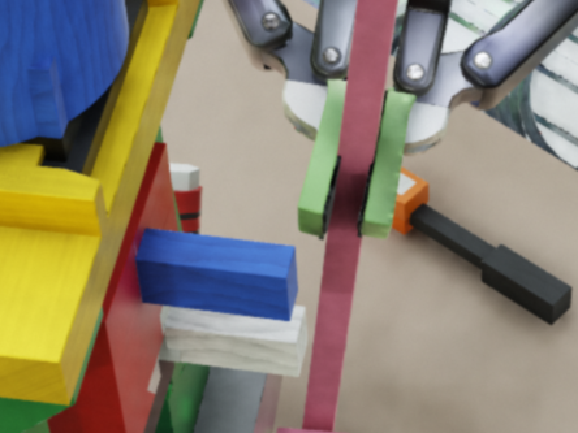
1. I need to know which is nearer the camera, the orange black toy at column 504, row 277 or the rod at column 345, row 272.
The rod, by the look of it.
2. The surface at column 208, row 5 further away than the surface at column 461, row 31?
No.
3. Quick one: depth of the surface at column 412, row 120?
Maybe 21.3 inches.
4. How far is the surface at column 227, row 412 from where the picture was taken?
That's 23.5 inches.
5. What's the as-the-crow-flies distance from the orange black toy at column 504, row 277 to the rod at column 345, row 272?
They're about 6.8 inches apart.
